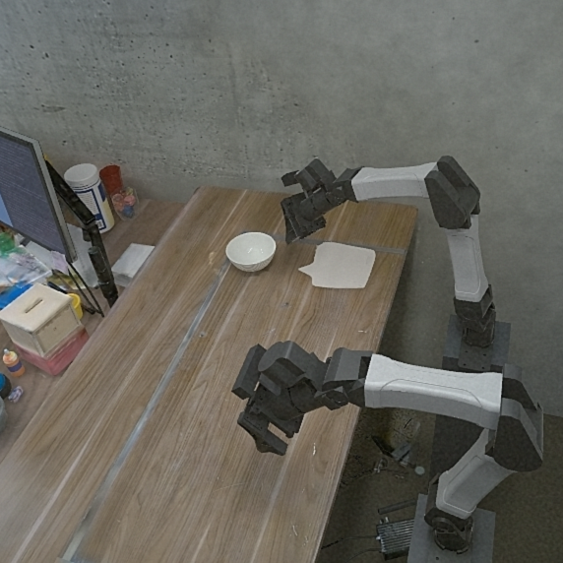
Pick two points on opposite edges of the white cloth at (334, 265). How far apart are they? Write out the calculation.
True size ≈ 16.6 cm
Opposite edges: (312, 263), (371, 269)
Apparent size = √((371 − 312)² + (269 − 263)²) = 59 px
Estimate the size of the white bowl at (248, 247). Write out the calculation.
True size ≈ 13.6 cm
Opposite edges: (226, 251), (274, 251)
Apparent size = 274 − 226 = 48 px
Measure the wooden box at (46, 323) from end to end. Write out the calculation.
True size ≈ 16.6 cm
Opposite edges: (22, 293), (60, 341)
Apparent size = √((60 − 22)² + (341 − 293)²) = 61 px
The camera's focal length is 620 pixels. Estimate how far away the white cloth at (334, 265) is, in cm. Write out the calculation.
Distance = focal length × true size ÷ apparent size = 620 × 16.6 ÷ 59 = 174.4 cm
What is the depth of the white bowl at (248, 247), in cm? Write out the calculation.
Distance = focal length × true size ÷ apparent size = 620 × 13.6 ÷ 48 = 175.7 cm
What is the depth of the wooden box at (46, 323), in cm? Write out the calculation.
Distance = focal length × true size ÷ apparent size = 620 × 16.6 ÷ 61 = 168.7 cm
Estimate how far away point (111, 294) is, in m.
1.817
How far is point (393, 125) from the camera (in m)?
1.740
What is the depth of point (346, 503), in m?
2.129
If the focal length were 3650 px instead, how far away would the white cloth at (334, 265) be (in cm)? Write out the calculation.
Distance = focal length × true size ÷ apparent size = 3650 × 16.6 ÷ 59 = 1026.9 cm
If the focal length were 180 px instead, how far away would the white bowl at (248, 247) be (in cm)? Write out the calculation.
Distance = focal length × true size ÷ apparent size = 180 × 13.6 ÷ 48 = 51.0 cm
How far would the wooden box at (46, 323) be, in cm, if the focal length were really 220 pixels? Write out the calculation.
Distance = focal length × true size ÷ apparent size = 220 × 16.6 ÷ 61 = 59.9 cm
